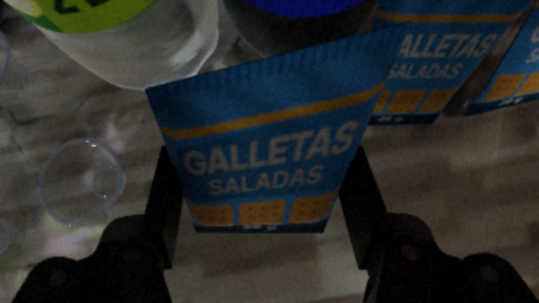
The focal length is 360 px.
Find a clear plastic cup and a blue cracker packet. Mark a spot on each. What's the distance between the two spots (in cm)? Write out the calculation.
Clear plastic cup: pixel (83, 193), depth ≈ 24.3 cm
Blue cracker packet: pixel (291, 168), depth ≈ 12.0 cm
Offset in the image plane ≈ 13.0 cm
Depth offset = 24.3 − 12.0 = 12.3 cm
Total distance = √(offset in the image plane² + depth offset²) = √(13.0² + 12.3²) = 17.9 cm
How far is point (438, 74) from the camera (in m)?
0.198
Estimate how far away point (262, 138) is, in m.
0.107
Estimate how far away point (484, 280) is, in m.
0.090
